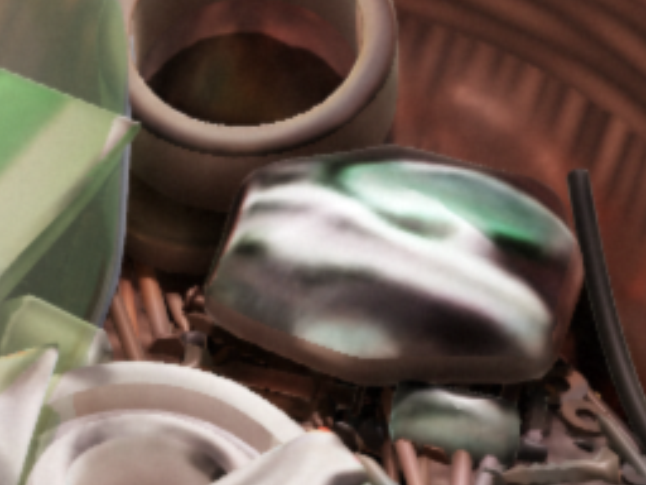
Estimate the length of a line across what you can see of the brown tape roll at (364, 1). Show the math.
Physical span: about 3.8 cm
Edges: (128, 72), (398, 46)
Apparent span = sqrt((398 - 128)^2 + (72 - 46)^2) = 271 px
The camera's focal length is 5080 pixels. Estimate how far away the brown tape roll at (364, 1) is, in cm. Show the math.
Depth = focal length * physical span / apparent span = 5080 * 3.8 / 271 = 71.2 cm
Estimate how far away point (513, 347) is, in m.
0.698
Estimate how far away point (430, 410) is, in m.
0.698
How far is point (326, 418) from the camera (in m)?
0.703
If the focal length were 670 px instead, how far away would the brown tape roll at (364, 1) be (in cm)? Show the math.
Depth = focal length * physical span / apparent span = 670 * 3.8 / 271 = 9.4 cm
